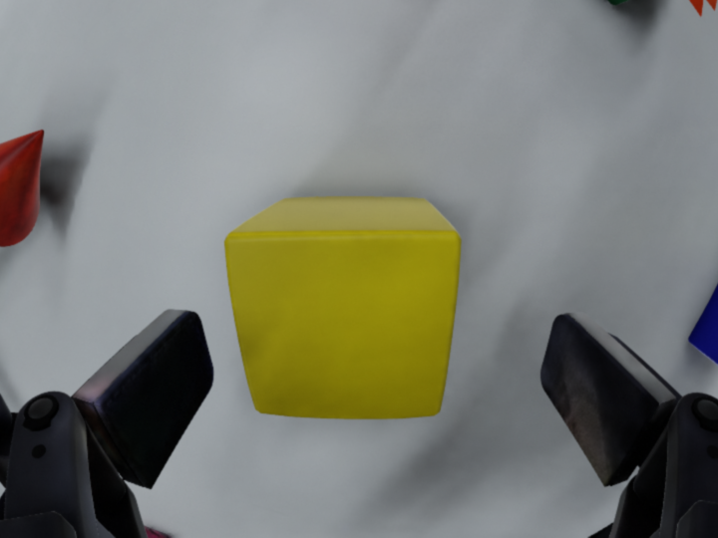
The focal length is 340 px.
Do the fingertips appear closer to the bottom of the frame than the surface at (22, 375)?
No.

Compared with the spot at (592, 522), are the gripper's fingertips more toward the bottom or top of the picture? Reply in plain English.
The gripper's fingertips are closer to the top edge than the spot at (592, 522).

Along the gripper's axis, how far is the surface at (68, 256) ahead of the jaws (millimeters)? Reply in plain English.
Estimated 31 millimeters.

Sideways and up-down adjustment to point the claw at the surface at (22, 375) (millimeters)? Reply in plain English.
Shift 267 millimeters to the left and 86 millimeters down.

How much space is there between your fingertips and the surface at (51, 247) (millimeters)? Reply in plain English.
166 millimeters from the fingertips.

